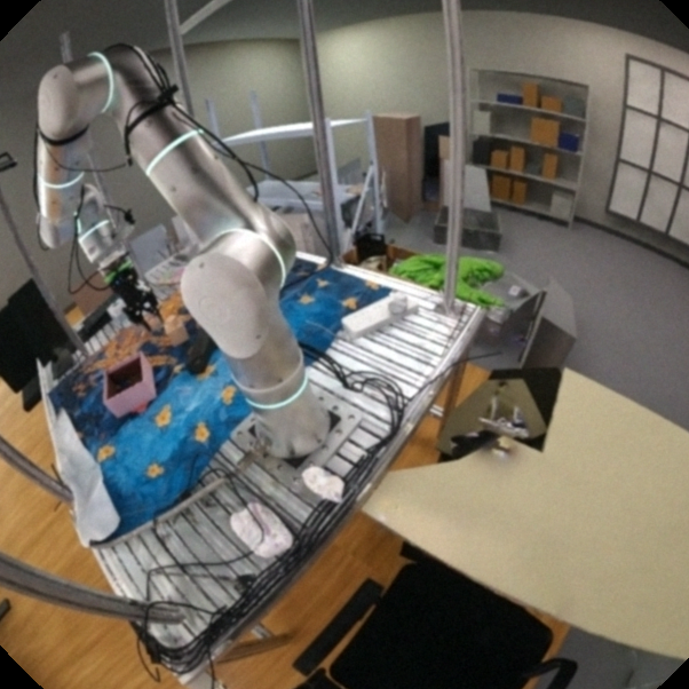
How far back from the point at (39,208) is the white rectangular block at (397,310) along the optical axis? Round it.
About 48 cm.
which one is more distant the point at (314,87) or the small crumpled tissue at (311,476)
The point at (314,87).
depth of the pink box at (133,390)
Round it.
About 73 cm.
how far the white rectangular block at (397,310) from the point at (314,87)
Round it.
About 73 cm.
